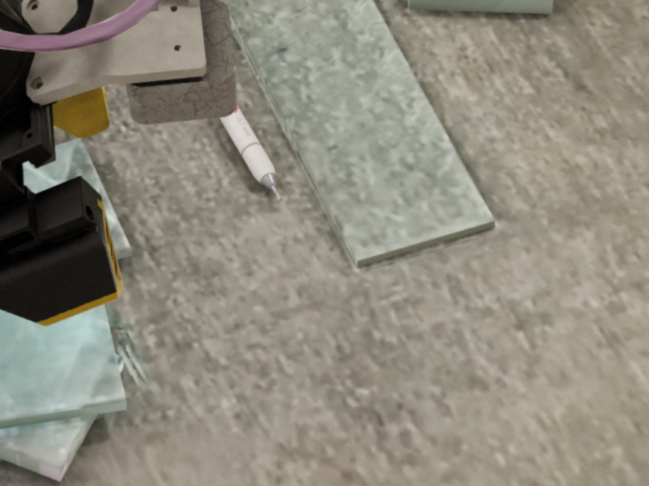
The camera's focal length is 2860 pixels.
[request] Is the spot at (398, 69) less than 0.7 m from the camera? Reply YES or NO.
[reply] NO
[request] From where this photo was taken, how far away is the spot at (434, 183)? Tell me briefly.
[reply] Looks like 1.26 m.
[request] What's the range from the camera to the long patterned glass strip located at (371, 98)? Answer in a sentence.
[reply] I'd estimate 1.29 m.
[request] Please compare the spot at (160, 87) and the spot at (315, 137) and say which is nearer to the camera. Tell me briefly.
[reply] The spot at (160, 87).
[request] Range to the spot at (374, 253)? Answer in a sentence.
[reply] It's 1.23 m away.
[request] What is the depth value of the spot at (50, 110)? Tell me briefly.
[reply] Approximately 1.09 m.
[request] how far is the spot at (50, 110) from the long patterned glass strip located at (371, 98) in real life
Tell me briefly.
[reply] About 0.23 m apart.
